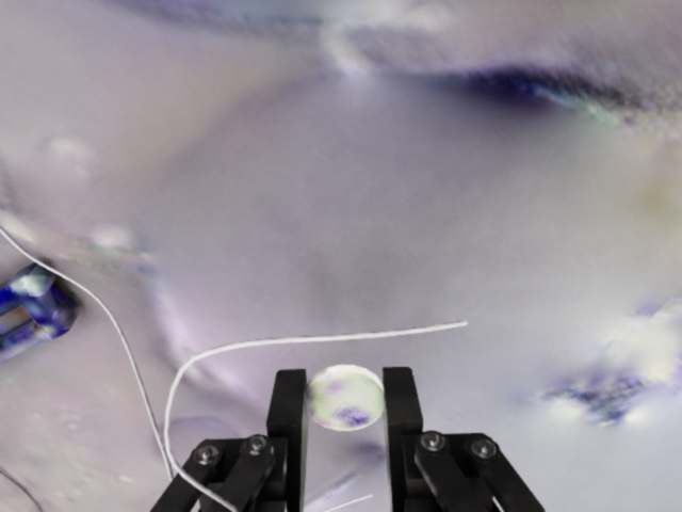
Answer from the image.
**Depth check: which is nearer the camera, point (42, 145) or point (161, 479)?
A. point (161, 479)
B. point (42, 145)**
B.

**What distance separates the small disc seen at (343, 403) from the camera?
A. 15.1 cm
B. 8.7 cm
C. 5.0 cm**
A.

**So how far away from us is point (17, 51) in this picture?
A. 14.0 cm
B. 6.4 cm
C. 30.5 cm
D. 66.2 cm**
A.

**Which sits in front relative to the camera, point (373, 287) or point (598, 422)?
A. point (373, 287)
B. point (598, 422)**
A.

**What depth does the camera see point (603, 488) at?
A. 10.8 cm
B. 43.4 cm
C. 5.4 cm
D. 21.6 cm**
D.

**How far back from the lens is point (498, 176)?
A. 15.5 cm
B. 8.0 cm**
A.

